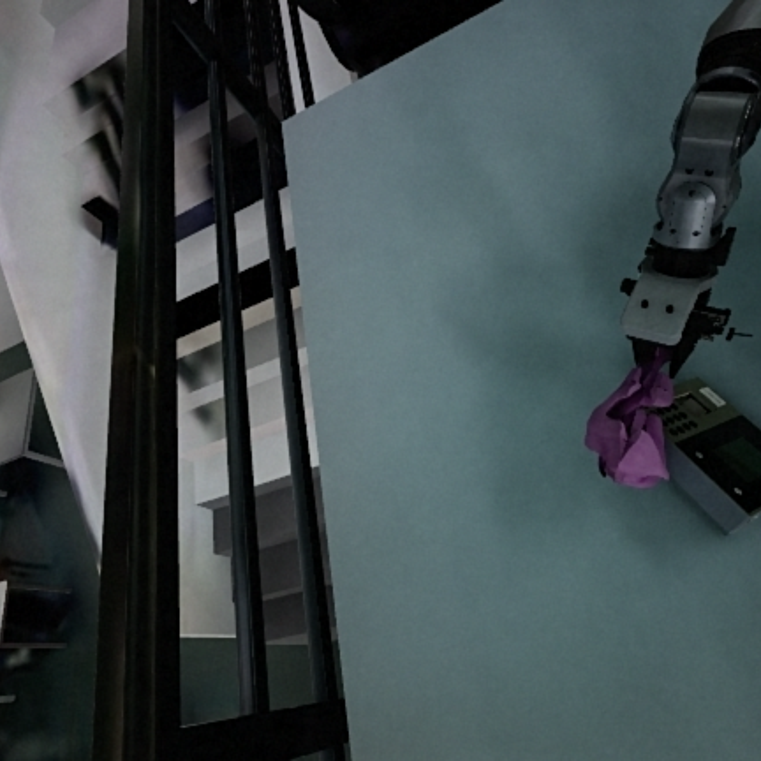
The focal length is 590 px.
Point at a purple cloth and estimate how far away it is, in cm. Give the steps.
Pixel: (610, 427)
Edges: (625, 484), (632, 368)
Span in pixels = sqrt((632 - 625)**2 + (484 - 368)**2) = 116 px
Real span ~ 11.1 cm
Depth = focal length * real span / span in pixels = 590 * 11.1 / 116 = 56.5 cm
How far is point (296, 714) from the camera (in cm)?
80.0
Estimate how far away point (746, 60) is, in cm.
45.8
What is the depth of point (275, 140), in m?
1.597
